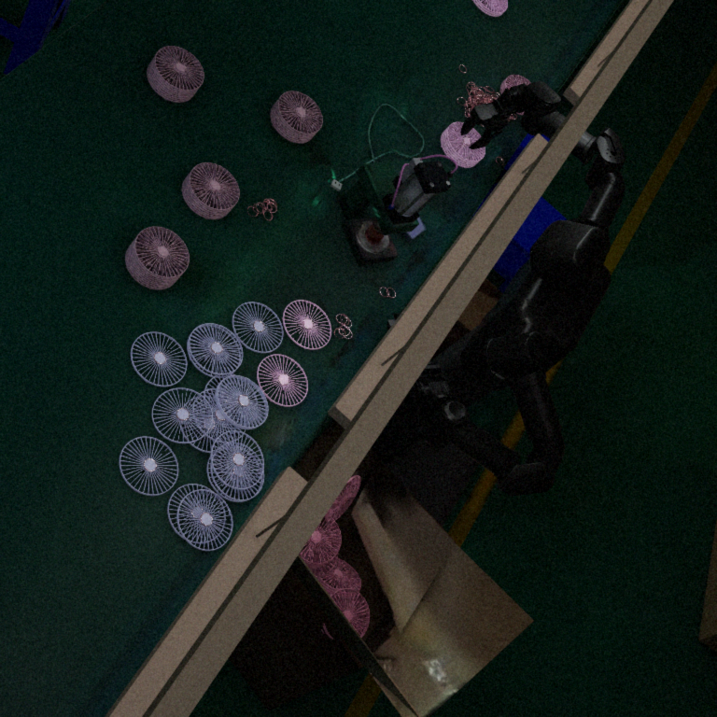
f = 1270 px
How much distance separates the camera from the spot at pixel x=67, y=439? Its depth is about 2.78 meters.
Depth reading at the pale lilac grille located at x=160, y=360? Estimated at 2.98 meters.
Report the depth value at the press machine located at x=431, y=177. 3.22 meters.
